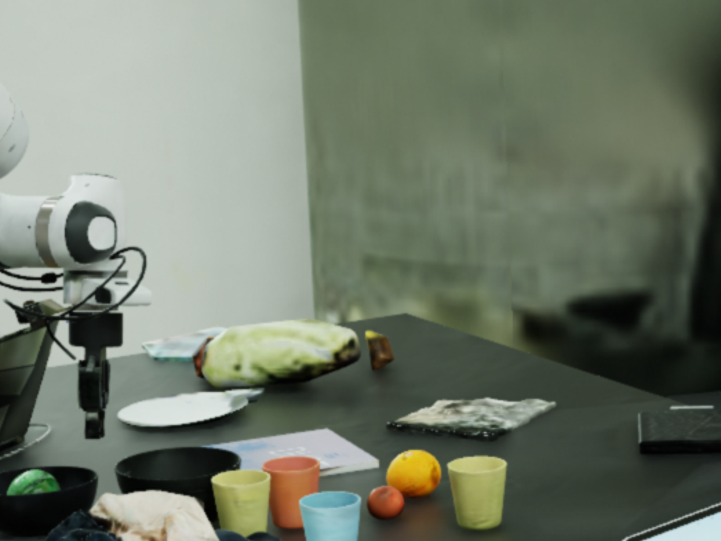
[INFO] the pale green lumpy bag at (265, 345) distance from lens (feet): 13.2
[INFO] the point at (124, 221) camera depth (feet): 11.0
[INFO] the pale green lumpy bag at (265, 345) to the crinkled bag at (469, 423) dist (feet): 1.5
[INFO] sensor-to-point at (275, 507) distance (feet): 10.7
